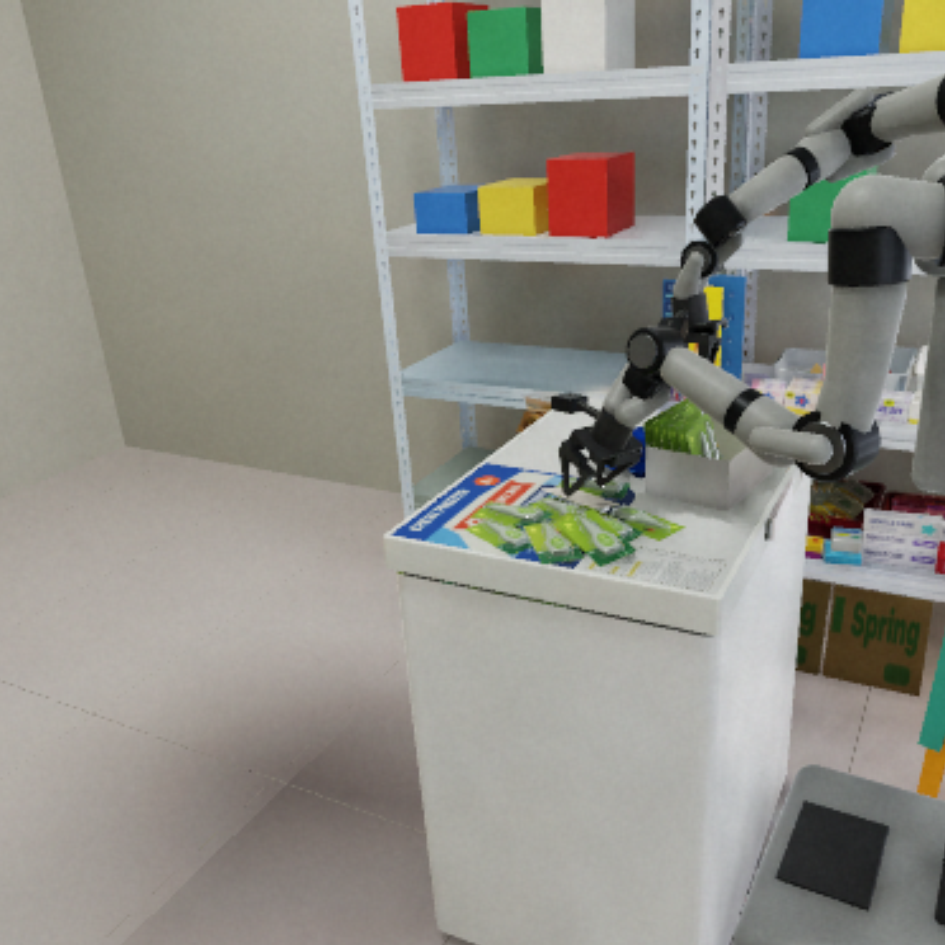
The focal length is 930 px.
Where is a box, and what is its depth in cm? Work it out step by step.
Location: (590, 207)
Edges: (590, 152), (590, 236)
Size in the image = 236 - 152 = 84 px
Real size ≈ 19.8 cm
Depth = focal length * real size / size in the image = 930 * 19.8 / 84 = 219.2 cm
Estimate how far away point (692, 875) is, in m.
1.37
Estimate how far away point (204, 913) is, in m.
1.79
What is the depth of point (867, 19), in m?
1.90
